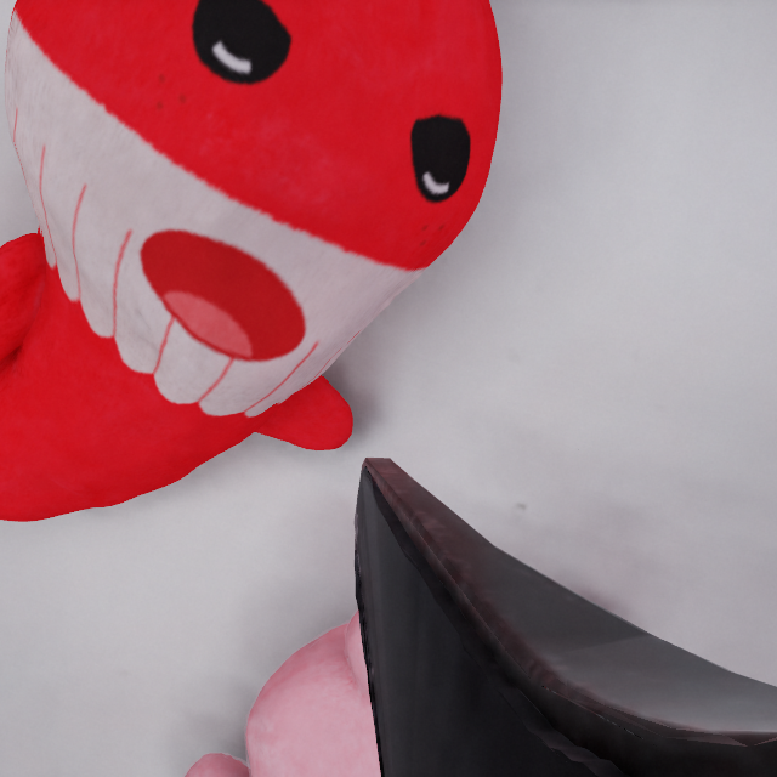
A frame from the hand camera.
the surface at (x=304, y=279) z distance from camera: 23.5 centimeters.
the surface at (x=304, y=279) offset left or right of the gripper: 2.7 centimeters to the right.
